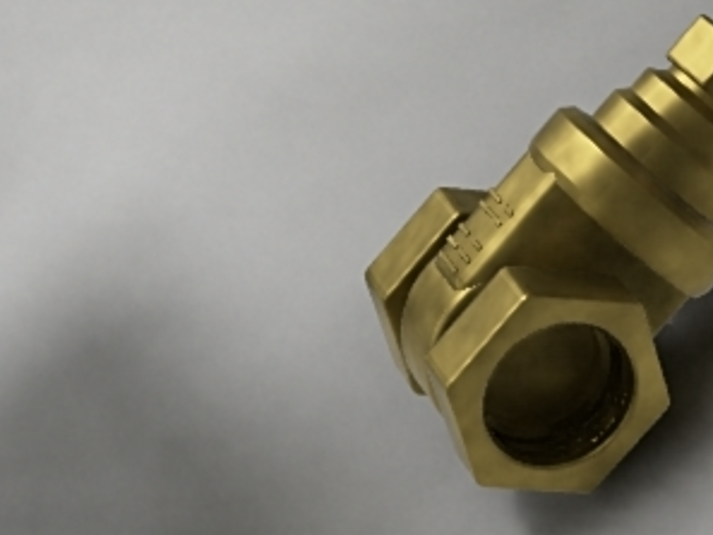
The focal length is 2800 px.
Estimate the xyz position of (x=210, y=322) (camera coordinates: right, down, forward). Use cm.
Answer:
(-2.0, 0.8, 38.5)

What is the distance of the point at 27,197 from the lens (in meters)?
0.446

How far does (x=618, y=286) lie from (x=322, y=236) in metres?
0.086

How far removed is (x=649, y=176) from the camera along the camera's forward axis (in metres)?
0.302

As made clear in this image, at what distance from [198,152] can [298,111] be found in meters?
0.019

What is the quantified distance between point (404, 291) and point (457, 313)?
0.044ft

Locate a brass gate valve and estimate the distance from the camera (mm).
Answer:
(598,209), 301 mm

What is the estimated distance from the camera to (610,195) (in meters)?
0.301

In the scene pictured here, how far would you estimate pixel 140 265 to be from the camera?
1.339ft

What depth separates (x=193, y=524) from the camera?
1.151 feet

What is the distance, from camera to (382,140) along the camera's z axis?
394mm

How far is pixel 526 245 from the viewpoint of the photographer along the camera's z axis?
305 millimetres

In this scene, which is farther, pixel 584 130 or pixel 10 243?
pixel 10 243

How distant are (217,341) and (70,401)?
0.025m

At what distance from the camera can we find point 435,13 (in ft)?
1.351

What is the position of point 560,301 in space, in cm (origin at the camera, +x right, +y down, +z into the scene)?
(2.2, 0.4, 29.8)
